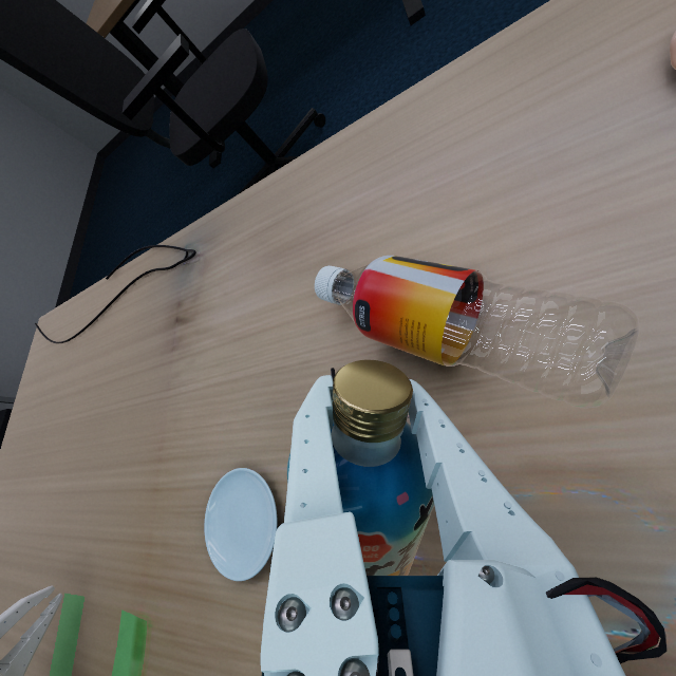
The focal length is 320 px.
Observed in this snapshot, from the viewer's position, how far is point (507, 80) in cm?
29.5

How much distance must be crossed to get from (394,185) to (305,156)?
0.509 feet

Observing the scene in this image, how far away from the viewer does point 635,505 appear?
0.577 ft

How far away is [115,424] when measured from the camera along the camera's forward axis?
464mm

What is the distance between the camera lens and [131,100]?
0.915m

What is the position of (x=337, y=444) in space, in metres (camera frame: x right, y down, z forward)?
(0.000, 0.041, 0.123)

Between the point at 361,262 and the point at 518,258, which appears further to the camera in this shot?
the point at 361,262

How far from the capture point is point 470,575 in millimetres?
63

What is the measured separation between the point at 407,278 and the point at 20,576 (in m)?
0.700

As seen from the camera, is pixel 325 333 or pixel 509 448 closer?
pixel 509 448

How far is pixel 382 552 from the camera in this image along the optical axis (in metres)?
0.117

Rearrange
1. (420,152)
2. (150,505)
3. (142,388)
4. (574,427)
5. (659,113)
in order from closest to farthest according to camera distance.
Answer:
(574,427), (659,113), (420,152), (150,505), (142,388)

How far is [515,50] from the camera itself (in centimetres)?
30.0

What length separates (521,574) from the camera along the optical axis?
66 mm

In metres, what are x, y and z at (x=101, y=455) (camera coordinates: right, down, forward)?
(-0.336, 0.168, 0.458)

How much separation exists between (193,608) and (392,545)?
0.995 ft

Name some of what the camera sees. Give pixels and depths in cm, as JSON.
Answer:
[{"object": "plastic bottle", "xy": [518, 319], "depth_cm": 17.4}, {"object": "small white saucer plate", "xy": [243, 528], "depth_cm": 29.5}]

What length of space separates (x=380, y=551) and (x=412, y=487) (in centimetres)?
2.5
